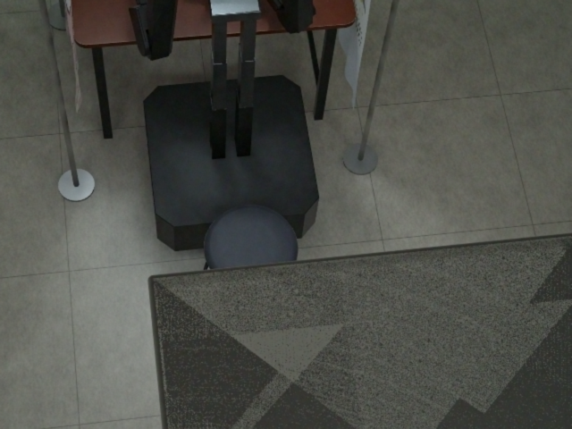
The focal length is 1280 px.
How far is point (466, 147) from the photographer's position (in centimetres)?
515.4

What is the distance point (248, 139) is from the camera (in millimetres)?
4682

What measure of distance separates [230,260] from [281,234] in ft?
0.671

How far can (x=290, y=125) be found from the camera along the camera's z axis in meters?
4.858

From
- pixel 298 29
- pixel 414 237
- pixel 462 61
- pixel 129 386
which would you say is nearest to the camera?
pixel 298 29

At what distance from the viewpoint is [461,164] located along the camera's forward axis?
5119 millimetres

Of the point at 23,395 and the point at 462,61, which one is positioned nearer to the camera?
the point at 23,395

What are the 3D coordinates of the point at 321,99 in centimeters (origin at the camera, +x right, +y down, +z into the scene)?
(13.9, -45.1, 503.0)

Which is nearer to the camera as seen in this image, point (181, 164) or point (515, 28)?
point (181, 164)

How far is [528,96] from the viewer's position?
5.281m

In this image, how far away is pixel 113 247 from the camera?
486.7 centimetres

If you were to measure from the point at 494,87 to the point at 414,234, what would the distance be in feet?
2.553

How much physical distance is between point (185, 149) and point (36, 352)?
924mm

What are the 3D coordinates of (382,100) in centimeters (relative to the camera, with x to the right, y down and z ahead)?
(39.6, -46.5, 523.3)

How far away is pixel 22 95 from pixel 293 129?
113.5cm

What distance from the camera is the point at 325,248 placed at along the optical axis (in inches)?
193.60

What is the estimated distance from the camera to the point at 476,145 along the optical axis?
5.163 metres

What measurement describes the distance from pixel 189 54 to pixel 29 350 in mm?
1418

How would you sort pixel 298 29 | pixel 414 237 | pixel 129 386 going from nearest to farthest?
pixel 298 29
pixel 129 386
pixel 414 237

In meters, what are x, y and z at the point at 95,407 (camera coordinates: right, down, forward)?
(-0.682, 0.691, 4.580)

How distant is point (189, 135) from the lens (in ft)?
15.798

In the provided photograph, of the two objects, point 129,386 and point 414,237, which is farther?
point 414,237

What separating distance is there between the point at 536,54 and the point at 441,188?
77.9 centimetres
